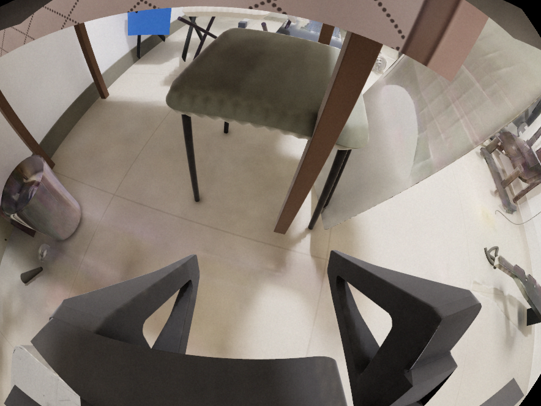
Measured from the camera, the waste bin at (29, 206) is 14.9 inches away.
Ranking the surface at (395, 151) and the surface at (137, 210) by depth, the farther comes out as the surface at (137, 210).
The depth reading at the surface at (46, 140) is 26.4 inches.
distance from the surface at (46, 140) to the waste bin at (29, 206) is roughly 22.8 inches
